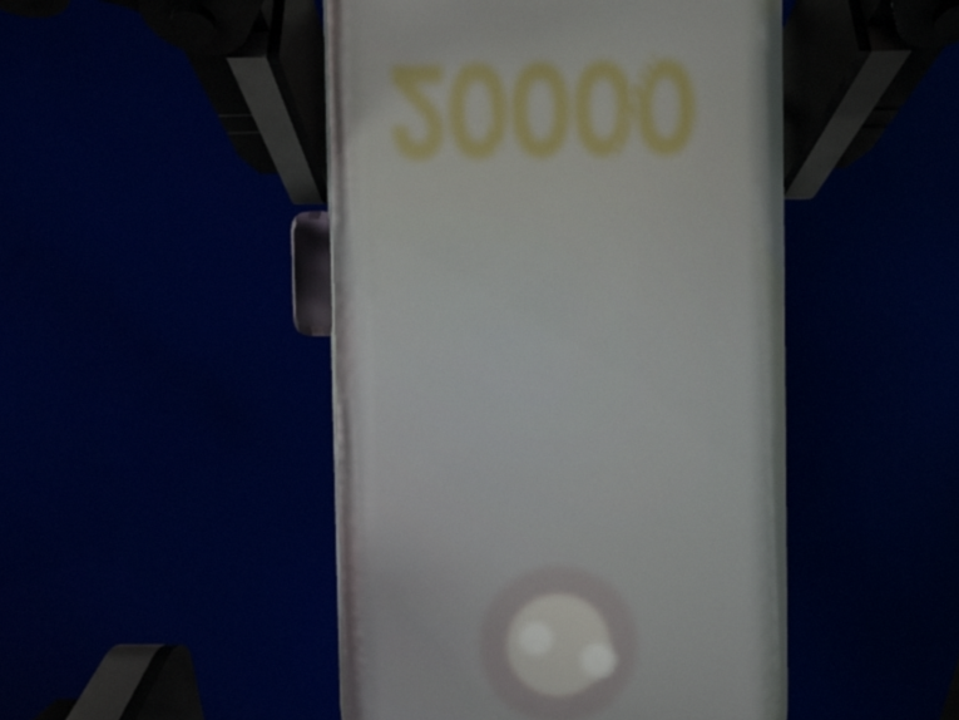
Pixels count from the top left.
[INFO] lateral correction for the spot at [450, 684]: Left.
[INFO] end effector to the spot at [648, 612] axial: 2.3 centimeters.
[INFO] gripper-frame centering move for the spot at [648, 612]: 1.5 centimeters right / 1.3 centimeters down.
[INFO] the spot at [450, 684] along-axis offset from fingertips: 1.9 centimeters.
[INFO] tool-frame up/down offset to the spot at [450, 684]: 2.3 centimeters down.
